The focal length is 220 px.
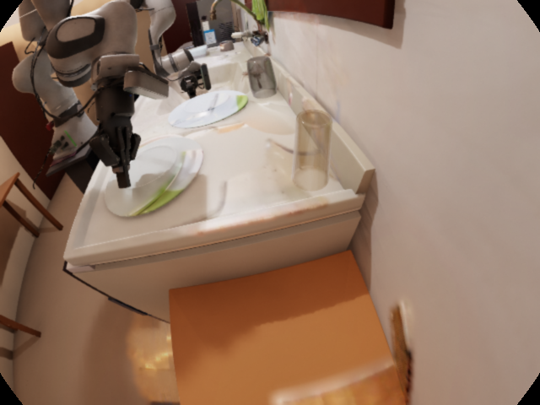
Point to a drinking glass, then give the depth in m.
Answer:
(310, 132), 0.276 m

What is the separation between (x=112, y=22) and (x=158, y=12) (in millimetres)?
619

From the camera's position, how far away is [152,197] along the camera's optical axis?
363mm

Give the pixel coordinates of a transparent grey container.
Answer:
[261,78]

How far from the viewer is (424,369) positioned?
189 mm

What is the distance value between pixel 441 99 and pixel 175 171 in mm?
424

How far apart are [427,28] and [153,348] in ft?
4.887

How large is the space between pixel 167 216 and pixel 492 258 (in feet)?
1.400

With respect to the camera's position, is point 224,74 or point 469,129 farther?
point 224,74

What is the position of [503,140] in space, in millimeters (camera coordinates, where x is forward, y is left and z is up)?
(87, -164, 44)

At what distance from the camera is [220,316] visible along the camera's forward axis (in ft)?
1.180

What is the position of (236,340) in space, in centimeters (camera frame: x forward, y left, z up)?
(33.1, 5.8, -24.2)

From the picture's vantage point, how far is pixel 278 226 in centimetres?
32.4

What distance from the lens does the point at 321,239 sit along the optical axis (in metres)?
0.381

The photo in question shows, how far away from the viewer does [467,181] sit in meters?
0.132

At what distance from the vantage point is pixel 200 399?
25.8cm

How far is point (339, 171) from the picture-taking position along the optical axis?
0.356 m

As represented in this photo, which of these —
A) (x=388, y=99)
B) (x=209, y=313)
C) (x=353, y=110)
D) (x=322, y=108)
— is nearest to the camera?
(x=388, y=99)

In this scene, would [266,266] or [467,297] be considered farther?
[266,266]
